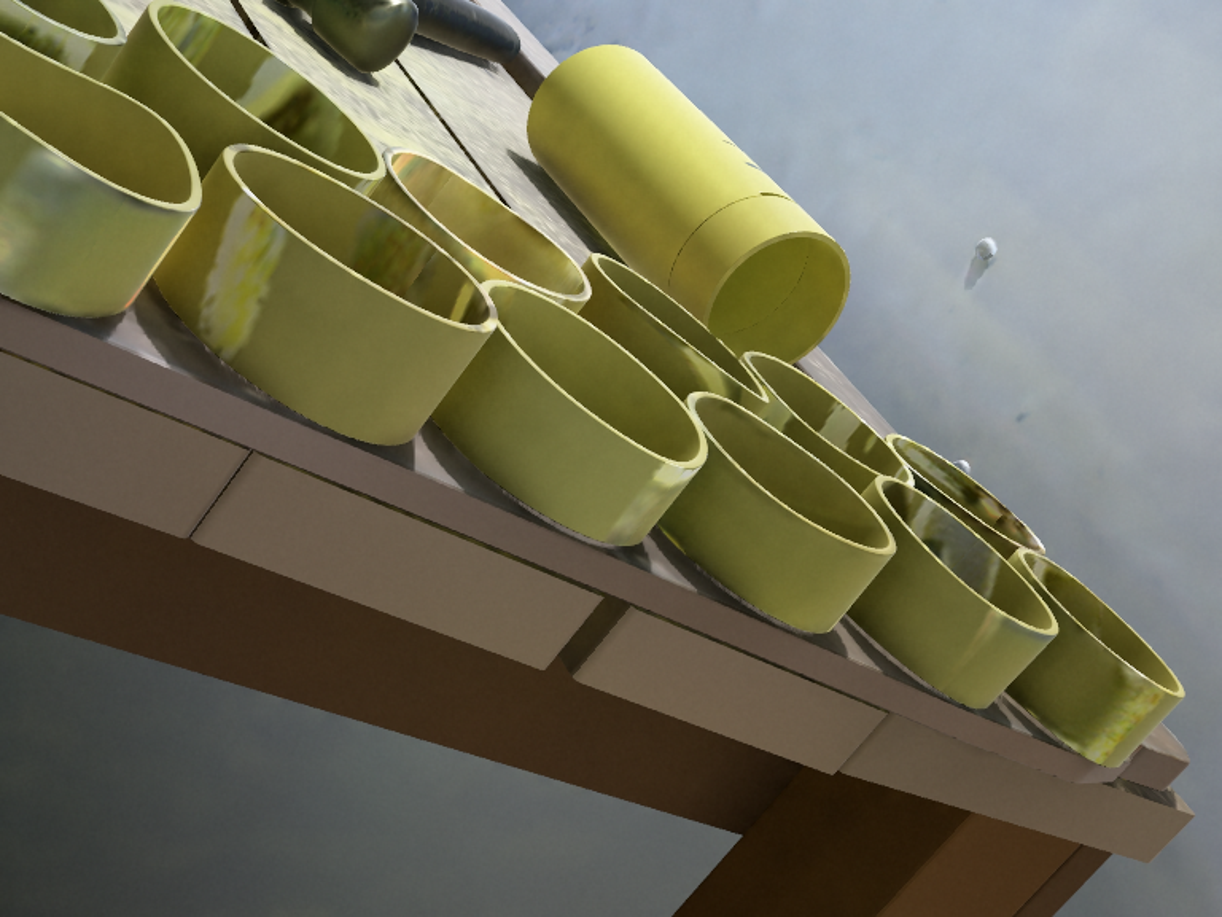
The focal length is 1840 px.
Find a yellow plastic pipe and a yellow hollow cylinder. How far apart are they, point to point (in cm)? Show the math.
Yellow plastic pipe: pixel (681, 163), depth ~ 56.4 cm
Yellow hollow cylinder: pixel (799, 327), depth ~ 57.3 cm
Difference in the image plane ~ 6.2 cm
Depth difference = 57.3 - 56.4 = 0.9 cm
Distance = sqrt(difference in the image plane**2 + depth difference**2) = sqrt(6.2**2 + 0.9**2) = 6.3 cm
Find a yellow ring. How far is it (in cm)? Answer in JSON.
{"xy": [971, 602], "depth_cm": 37.8}
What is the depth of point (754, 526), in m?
0.34
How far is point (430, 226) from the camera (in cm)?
34.8
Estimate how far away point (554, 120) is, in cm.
60.8
